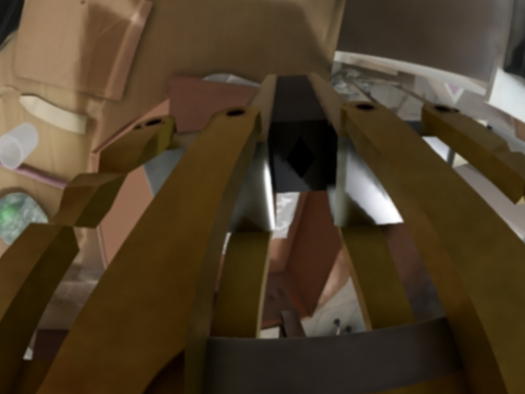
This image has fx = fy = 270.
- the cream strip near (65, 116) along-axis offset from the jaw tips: 8.9 cm
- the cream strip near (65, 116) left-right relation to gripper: left
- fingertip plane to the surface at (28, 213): 4.0 cm
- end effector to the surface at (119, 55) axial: 11.4 cm
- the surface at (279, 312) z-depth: 35.3 cm
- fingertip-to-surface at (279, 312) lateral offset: left 1.5 cm
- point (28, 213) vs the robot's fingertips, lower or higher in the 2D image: lower
